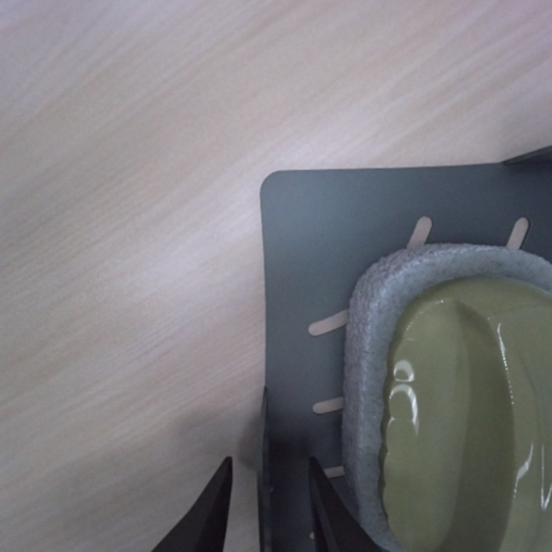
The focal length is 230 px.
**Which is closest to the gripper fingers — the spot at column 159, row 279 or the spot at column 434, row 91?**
spot at column 159, row 279

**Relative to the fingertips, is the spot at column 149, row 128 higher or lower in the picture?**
higher

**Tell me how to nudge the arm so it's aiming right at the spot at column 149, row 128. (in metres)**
left by 0.049; up by 0.153

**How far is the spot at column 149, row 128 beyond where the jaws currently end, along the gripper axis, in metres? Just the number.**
0.007

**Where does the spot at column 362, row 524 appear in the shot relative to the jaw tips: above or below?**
below

